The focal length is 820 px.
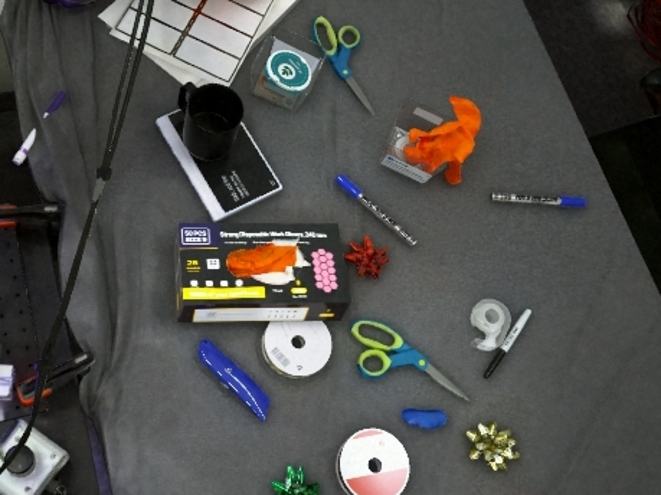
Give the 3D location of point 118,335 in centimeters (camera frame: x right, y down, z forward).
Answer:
(-29.5, 12.3, 113.5)

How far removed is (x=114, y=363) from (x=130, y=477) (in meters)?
0.152

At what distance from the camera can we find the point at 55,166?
3.896 ft

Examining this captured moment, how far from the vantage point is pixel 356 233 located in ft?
4.255

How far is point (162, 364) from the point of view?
1151 millimetres

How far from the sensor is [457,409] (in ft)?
4.064

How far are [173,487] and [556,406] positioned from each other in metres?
0.584

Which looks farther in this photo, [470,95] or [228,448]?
[470,95]

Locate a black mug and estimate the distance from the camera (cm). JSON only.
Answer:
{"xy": [215, 114], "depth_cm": 125.9}

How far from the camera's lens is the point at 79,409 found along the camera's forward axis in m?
1.100

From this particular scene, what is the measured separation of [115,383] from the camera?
1.122 meters

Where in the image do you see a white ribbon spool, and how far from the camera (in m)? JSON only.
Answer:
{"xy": [318, 341], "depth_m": 1.198}

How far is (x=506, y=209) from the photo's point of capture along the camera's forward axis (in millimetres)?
1384

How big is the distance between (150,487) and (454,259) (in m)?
0.577

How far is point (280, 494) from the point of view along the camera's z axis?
43.87 inches

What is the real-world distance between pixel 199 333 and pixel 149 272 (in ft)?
0.381

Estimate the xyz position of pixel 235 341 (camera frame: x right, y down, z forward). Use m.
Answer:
(-0.138, 0.136, 1.185)

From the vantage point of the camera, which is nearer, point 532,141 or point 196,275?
point 196,275

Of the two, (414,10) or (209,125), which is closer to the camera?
(209,125)
